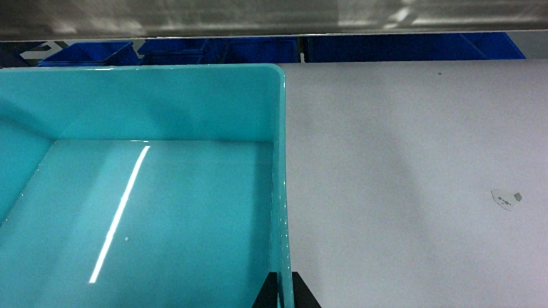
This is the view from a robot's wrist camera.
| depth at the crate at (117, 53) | 37.0 inches |
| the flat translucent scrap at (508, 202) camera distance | 8.4 inches |
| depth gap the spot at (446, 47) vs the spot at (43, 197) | 18.7 inches |
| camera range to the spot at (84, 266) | 5.8 inches |
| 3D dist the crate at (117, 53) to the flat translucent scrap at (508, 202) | 61.3 inches |
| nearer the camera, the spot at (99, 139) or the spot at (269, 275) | the spot at (269, 275) |
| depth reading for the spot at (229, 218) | 6.3 inches |
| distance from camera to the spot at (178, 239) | 6.0 inches |
